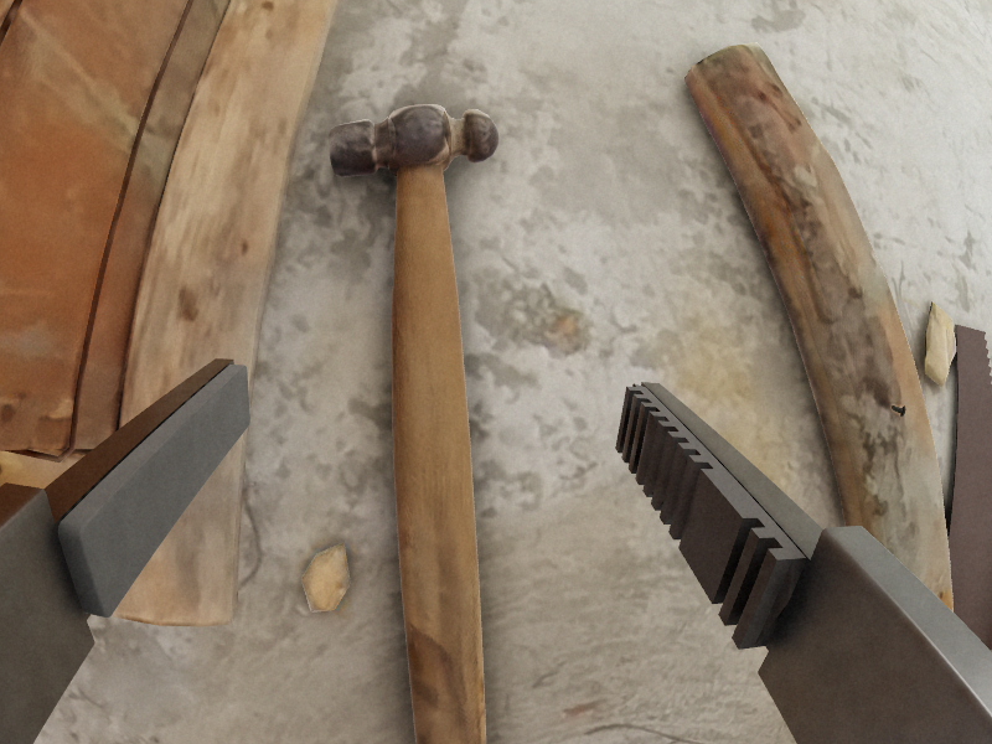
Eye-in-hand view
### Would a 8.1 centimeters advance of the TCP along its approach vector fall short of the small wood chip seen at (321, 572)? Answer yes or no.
yes

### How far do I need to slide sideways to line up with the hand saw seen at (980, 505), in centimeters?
right 36.8 centimeters

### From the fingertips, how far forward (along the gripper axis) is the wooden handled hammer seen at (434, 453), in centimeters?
11.5 centimeters

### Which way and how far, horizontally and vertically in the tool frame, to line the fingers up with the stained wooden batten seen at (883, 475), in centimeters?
right 22.8 centimeters, then down 8.0 centimeters

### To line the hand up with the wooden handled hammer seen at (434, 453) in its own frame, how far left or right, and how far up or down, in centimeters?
left 0.2 centimeters, then down 6.4 centimeters

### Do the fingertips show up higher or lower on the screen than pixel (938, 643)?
higher

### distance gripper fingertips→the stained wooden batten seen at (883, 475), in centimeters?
26.5 centimeters

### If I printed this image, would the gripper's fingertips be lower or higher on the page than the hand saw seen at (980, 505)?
higher

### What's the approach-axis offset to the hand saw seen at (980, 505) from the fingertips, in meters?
0.123 meters

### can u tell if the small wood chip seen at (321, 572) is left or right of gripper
left

